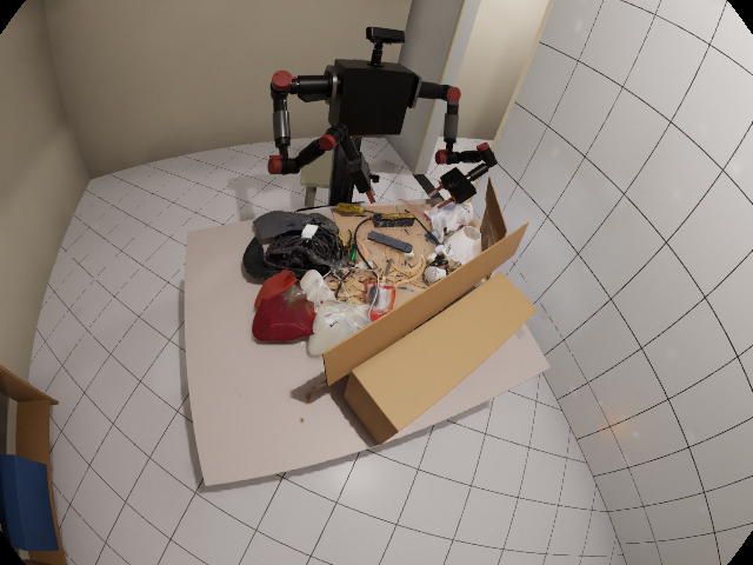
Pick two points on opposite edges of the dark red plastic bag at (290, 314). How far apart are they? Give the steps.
Physical size ≈ 20.5 cm
Edges: (253, 335), (314, 302)
Size in the image = √((314 - 253)² + (335 - 302)²) = 69 px
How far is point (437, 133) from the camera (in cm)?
263.9
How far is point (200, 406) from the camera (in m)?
0.709
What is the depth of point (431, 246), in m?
1.224
